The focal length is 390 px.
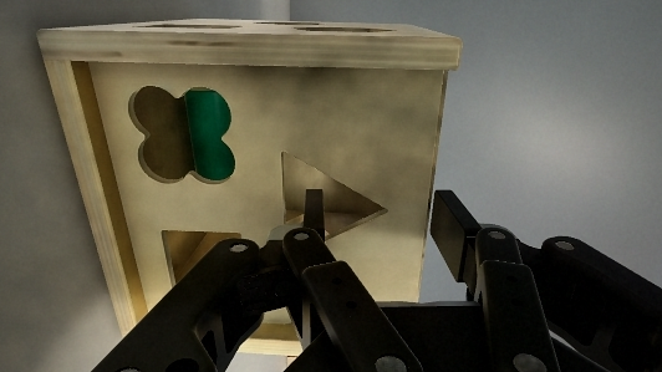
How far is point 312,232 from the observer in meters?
0.122

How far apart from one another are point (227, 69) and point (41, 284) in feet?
0.329

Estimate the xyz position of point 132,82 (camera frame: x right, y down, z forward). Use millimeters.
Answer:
(-73, -38, 146)

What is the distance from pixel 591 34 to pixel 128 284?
0.656m

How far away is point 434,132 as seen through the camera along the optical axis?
14.8 cm

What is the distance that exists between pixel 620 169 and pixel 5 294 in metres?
0.743

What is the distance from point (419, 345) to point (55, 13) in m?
0.162

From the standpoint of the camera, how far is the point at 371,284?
0.178 meters

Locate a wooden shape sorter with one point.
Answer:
[60, 57]

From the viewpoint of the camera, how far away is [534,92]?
0.589m

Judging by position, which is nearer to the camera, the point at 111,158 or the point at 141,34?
the point at 141,34

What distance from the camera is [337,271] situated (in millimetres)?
96

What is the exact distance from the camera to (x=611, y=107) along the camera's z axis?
23.09 inches

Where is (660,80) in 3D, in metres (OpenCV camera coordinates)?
(0.481, -0.154, 0.570)

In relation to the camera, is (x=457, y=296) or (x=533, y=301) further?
(x=457, y=296)

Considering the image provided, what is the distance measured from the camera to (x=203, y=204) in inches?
6.52

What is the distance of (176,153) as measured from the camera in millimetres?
215

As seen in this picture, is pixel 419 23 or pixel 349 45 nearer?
pixel 349 45
